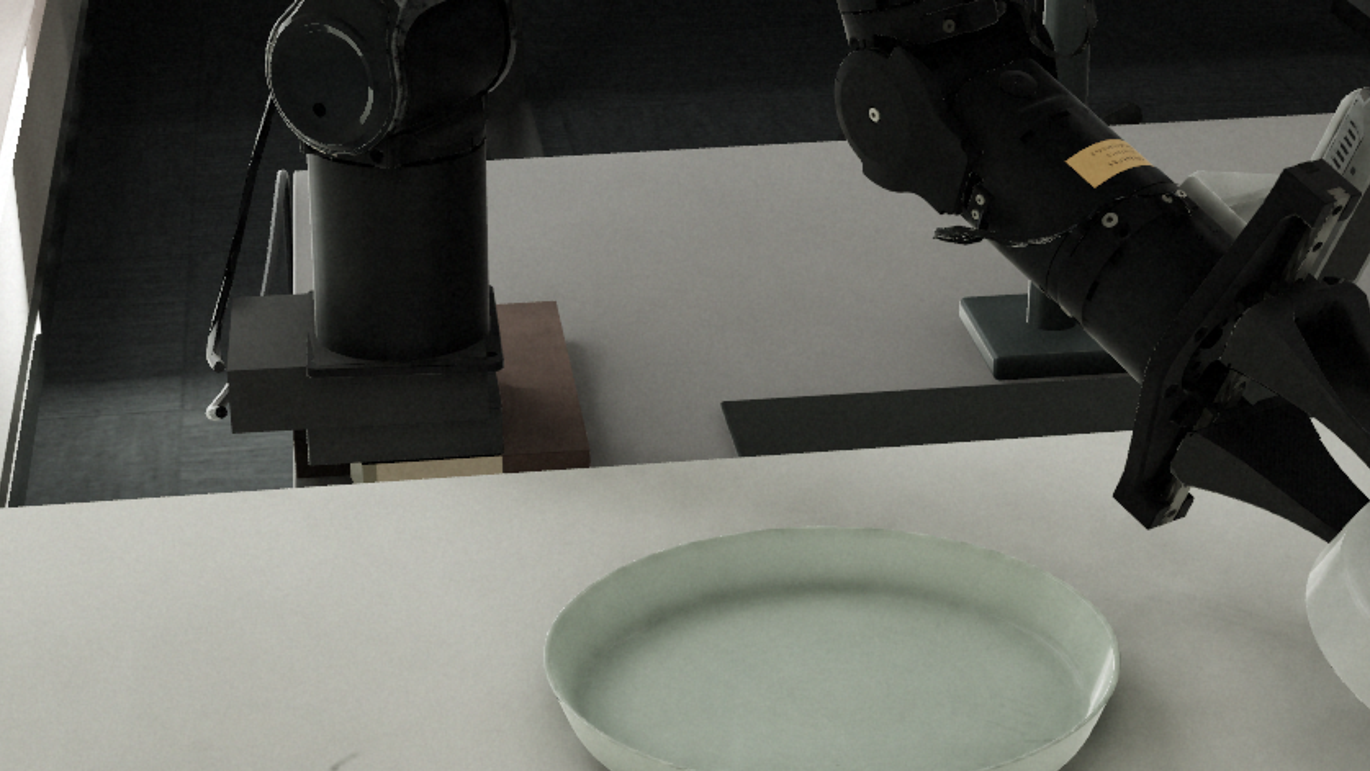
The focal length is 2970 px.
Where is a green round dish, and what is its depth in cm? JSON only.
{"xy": [739, 698], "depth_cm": 96.6}
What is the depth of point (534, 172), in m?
1.61
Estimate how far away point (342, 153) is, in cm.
115.6
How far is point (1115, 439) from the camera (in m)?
1.16
